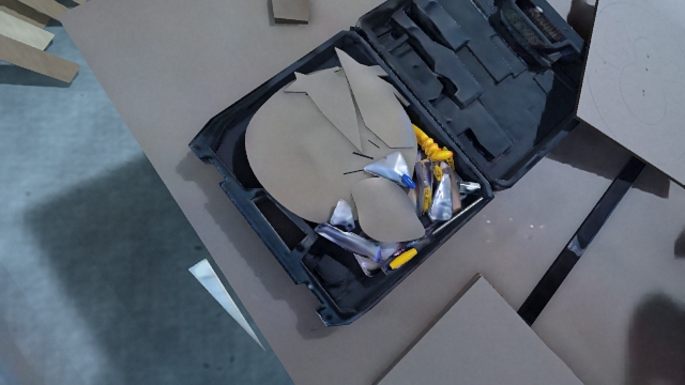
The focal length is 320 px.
The z-distance from the camera to the flat rounded cutout at (383,216) is 44.1 centimetres.
For the point at (154,214) versus the flat pointed panel at (332,95), closer to the camera is the flat pointed panel at (332,95).
Looking through the camera, the point at (99,147) is about 124.8 centimetres away.
Of the point at (339,359) and the long black strip at (597,212), the camera is farther from the long black strip at (597,212).
The image puts the point at (1,256) at a depth of 106.5 centimetres.
